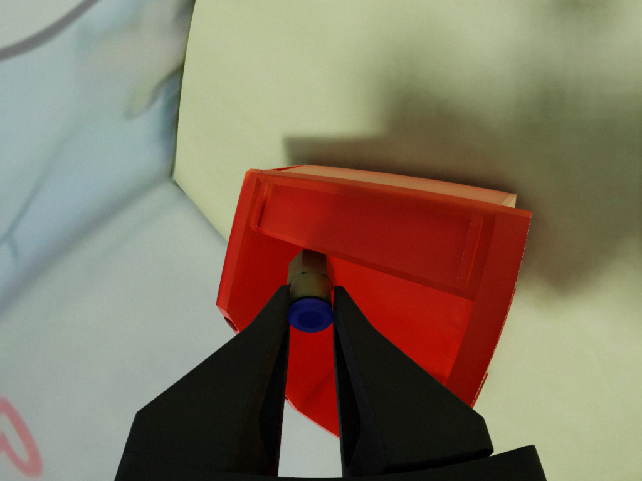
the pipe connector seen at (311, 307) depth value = 0.099 m
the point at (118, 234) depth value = 0.237 m
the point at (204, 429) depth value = 0.041 m
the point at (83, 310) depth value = 0.205 m
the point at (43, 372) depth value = 0.169 m
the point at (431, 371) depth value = 0.182 m
